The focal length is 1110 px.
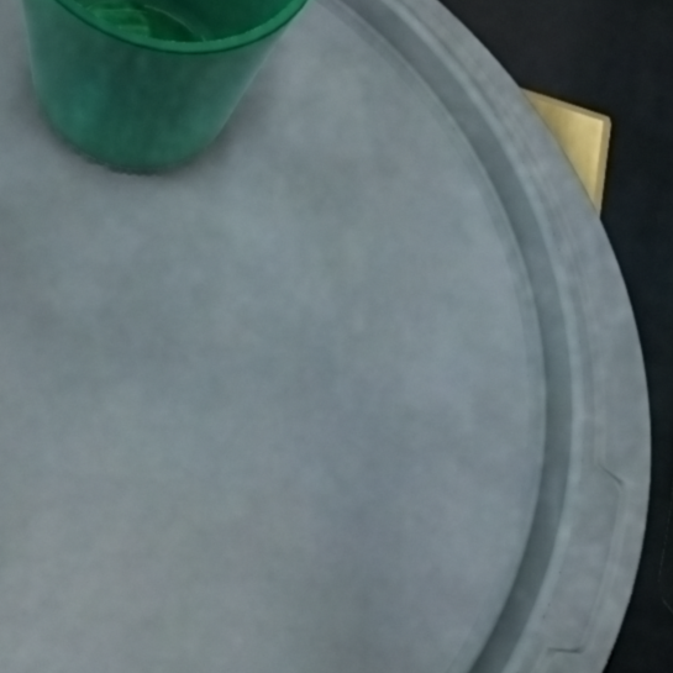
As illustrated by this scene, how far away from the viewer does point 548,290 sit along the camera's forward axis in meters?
0.350

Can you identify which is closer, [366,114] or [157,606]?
[157,606]

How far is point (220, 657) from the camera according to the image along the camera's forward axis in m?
0.292

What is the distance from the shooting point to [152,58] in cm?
25.2

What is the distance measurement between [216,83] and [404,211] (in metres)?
0.094

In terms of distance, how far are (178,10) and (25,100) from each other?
5.5 cm

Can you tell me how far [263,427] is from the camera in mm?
315

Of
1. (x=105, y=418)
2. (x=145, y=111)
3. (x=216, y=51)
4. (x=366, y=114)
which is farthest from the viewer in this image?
(x=366, y=114)

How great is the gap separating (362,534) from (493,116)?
0.463 feet

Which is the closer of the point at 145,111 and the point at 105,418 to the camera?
the point at 145,111

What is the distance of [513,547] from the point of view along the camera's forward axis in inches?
12.80

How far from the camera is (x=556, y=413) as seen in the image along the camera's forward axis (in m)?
0.340

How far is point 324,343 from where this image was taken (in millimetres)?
327

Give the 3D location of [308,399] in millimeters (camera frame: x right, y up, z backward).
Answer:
(-8, -18, -321)

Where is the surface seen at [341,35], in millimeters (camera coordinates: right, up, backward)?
(2, 96, -361)

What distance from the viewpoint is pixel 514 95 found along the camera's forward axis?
363 millimetres

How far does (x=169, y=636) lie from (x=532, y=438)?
0.124 meters

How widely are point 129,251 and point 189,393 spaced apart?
0.147 feet

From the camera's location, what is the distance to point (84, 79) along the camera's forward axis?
274 mm

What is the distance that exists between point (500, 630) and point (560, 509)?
0.040m

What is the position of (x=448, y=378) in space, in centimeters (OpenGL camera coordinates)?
(3.4, -1.3, -33.5)

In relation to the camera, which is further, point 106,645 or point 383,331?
point 383,331

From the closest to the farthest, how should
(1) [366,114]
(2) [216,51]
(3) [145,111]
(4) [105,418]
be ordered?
1. (2) [216,51]
2. (3) [145,111]
3. (4) [105,418]
4. (1) [366,114]
